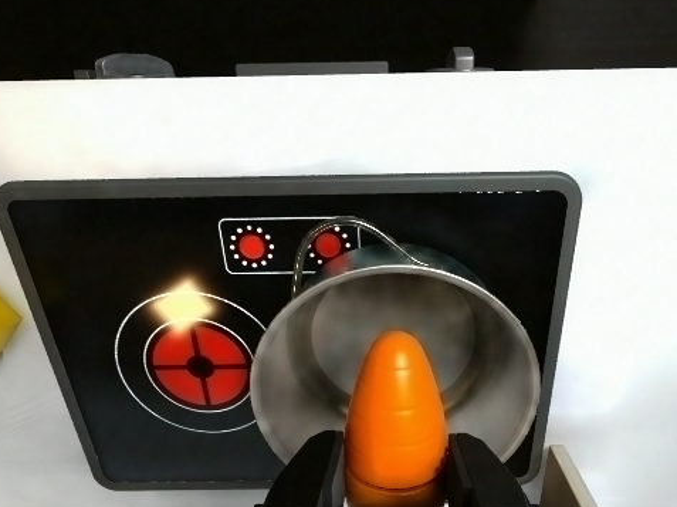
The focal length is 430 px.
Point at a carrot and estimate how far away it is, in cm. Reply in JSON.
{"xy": [409, 418], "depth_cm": 13.3}
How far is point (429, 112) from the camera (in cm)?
19.1
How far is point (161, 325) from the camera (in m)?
0.228
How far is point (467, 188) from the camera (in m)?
0.201
